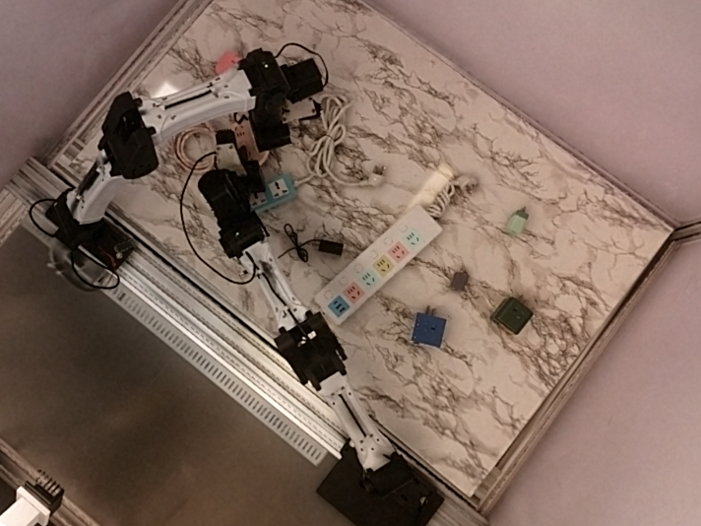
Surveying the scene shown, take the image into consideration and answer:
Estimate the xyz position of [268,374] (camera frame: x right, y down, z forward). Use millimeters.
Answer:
(-172, 234, 1263)

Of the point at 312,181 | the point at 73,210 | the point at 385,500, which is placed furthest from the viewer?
the point at 312,181

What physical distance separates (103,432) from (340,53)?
959mm

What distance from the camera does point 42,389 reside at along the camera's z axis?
1.233 metres

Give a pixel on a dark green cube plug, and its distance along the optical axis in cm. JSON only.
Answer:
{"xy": [513, 321], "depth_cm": 122.8}

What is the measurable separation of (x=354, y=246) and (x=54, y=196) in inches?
26.10

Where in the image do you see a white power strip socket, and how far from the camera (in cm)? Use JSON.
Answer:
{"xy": [383, 255], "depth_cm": 126.3}

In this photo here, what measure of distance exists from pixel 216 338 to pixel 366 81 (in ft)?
2.131

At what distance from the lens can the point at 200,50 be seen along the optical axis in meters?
1.340

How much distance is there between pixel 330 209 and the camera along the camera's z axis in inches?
51.30

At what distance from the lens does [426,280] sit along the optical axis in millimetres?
1291

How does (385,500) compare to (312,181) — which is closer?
(385,500)

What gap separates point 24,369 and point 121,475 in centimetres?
30.2

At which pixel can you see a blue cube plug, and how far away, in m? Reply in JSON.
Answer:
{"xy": [432, 327], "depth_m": 1.218}

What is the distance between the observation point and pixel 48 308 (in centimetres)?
125.5

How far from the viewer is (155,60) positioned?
1.374m

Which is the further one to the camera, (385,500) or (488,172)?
(488,172)

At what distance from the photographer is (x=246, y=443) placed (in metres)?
1.236

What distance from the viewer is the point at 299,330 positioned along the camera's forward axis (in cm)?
101.7

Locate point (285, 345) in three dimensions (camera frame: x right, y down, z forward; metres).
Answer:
(-0.107, 0.133, 0.981)
